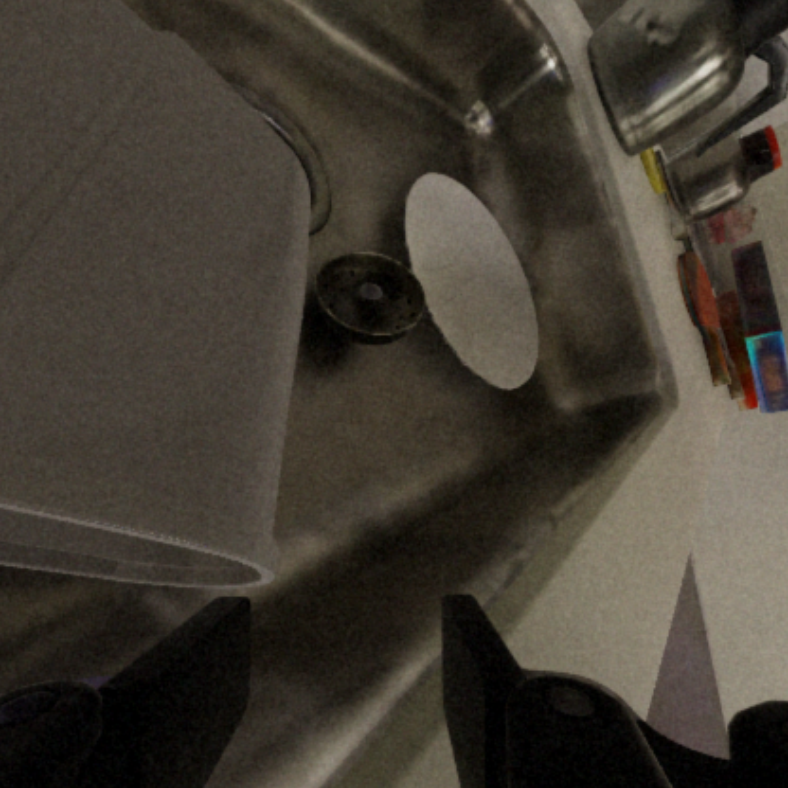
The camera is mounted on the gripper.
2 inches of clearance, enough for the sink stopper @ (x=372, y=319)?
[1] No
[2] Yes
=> 1
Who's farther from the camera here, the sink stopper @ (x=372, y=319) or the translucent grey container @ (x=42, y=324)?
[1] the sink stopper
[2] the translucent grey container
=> 1
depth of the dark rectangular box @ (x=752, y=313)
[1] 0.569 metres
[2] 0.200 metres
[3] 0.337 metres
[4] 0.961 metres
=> 4
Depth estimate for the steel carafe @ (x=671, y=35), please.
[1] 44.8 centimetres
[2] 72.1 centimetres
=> 1
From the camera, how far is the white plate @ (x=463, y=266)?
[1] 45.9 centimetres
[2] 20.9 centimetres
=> 1
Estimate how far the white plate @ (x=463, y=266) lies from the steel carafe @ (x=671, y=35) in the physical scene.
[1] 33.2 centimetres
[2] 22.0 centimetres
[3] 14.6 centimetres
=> 1
